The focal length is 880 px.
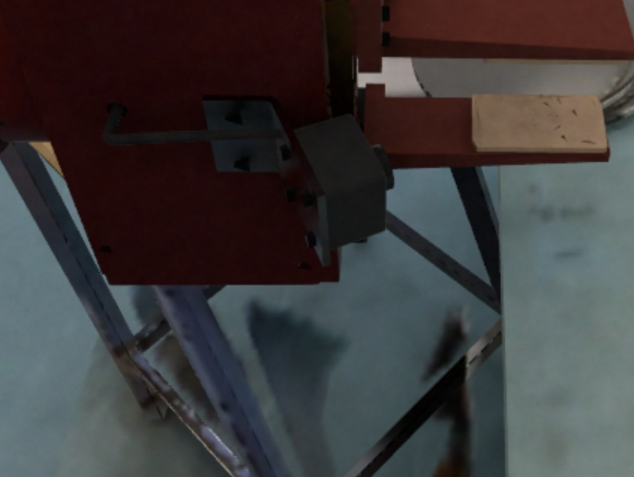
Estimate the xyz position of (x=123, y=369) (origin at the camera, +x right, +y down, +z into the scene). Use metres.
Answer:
(-0.231, 0.155, 1.178)

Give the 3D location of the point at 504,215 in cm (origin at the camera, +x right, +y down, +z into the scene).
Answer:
(6.3, -0.8, 29.4)

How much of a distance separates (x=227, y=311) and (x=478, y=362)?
0.45m

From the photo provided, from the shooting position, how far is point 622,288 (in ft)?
0.87

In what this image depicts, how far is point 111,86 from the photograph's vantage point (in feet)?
0.75

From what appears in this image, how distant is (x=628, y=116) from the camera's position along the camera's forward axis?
306 mm

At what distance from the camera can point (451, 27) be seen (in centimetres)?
22.2

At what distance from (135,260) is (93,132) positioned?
0.185 ft

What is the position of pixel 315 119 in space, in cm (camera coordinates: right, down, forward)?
(0.0, -3.1, 23.2)

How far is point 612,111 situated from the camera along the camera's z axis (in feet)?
0.99

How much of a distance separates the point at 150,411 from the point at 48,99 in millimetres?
1064

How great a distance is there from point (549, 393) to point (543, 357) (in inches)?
0.45

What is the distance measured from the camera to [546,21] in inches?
8.80

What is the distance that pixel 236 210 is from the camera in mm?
264

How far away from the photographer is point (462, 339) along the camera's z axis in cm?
121.4

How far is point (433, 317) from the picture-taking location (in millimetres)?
1248
